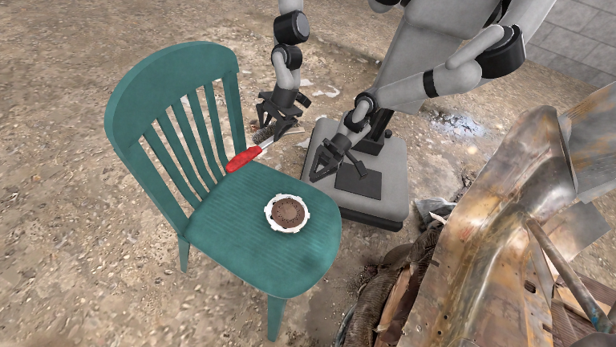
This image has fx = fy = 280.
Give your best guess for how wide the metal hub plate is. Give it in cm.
12.7 centimeters
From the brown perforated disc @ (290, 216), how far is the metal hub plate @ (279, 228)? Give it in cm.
4.8 centimeters
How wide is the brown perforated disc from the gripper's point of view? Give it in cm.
9.4 centimeters
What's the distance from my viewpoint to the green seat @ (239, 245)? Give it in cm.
72.7 centimeters
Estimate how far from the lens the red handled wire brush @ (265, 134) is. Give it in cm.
73.4 centimeters
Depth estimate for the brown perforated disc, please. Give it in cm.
77.4 centimeters
